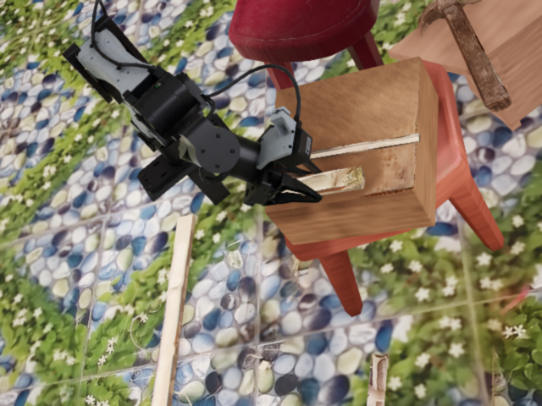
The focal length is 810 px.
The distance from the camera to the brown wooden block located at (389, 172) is 3.6 ft.
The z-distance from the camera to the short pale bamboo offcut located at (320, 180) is 3.8 ft.
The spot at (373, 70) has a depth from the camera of 4.0 ft.
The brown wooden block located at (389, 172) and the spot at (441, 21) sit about 1.4 ft from each other.
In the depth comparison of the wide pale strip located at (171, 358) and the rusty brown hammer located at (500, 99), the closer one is the rusty brown hammer.
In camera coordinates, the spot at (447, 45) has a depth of 4.6 ft.
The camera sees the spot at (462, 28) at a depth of 4.5 ft.
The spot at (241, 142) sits 3.6 ft from the camera.
